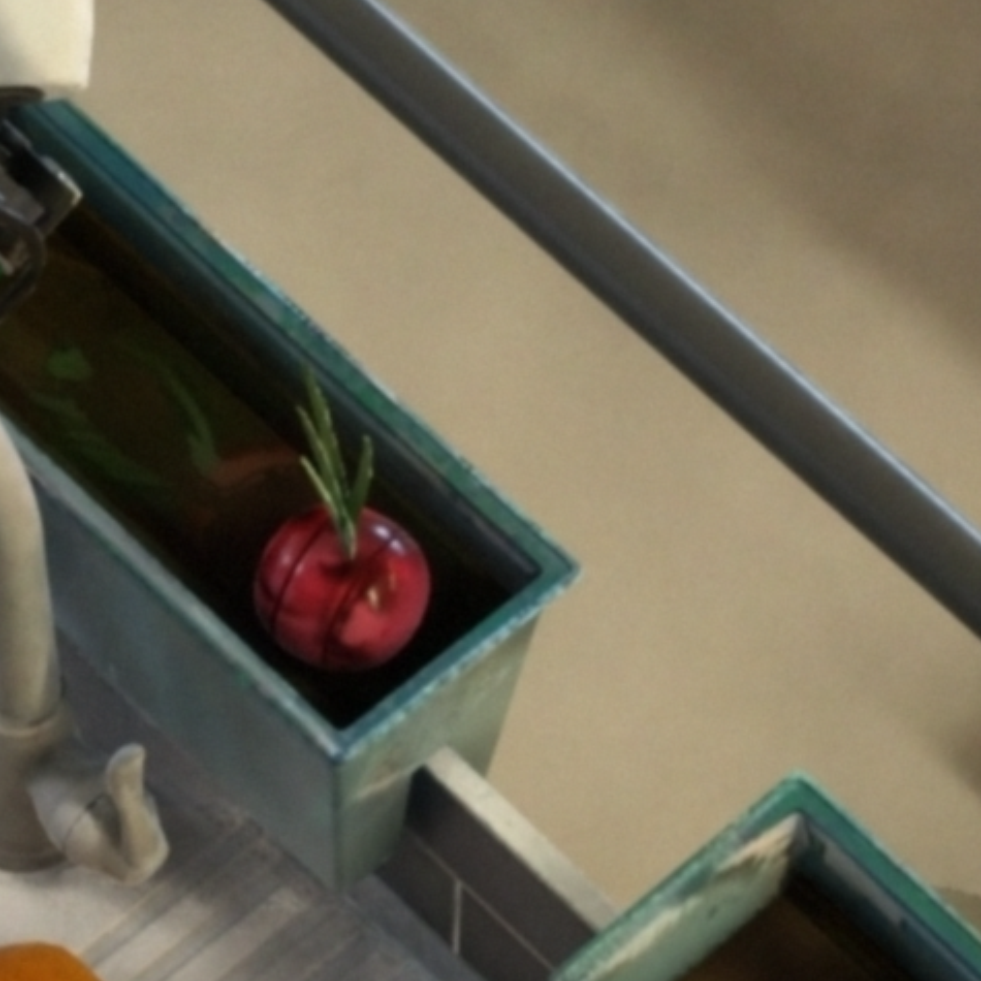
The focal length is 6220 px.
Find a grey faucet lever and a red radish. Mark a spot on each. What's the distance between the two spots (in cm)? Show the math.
Grey faucet lever: at (124, 820), depth: about 191.0 cm
Red radish: at (323, 568), depth: about 184.5 cm
Difference in the image plane: about 10.1 cm
Depth difference = 191.0 - 184.5 = 6.5 cm
Straight-line distance = sqrt(difference in the image plane^2 + depth difference^2) = sqrt(10.1^2 + 6.5^2) = 12.0 cm
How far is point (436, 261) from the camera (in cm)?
281.4
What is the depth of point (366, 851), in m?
1.906
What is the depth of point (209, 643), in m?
1.831
